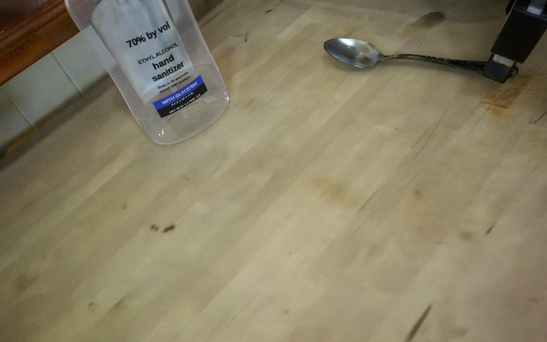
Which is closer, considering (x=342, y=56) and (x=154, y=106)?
(x=154, y=106)

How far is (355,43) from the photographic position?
1.783 feet

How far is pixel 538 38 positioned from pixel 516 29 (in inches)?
0.61

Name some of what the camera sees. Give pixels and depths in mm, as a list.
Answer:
- silver spoon [352,53]: 543 mm
- clear sanitizer bottle [179,63]: 478 mm

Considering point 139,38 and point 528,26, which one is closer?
point 528,26

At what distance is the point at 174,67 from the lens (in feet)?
1.563

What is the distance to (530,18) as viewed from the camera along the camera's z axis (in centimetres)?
33.8

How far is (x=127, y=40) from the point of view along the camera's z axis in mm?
444

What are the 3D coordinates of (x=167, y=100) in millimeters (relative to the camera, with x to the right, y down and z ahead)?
(-106, -70, 493)

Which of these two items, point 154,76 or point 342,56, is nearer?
point 154,76

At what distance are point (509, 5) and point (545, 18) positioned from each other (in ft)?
0.180

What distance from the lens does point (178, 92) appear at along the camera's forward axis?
1.620ft

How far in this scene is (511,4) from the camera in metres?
0.381

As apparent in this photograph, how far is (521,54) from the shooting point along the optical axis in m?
0.374

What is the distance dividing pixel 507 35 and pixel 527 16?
26mm

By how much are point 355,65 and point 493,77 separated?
0.145m

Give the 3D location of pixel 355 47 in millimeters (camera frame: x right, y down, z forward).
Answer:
(89, -135, 544)

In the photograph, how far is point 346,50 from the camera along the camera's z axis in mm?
544
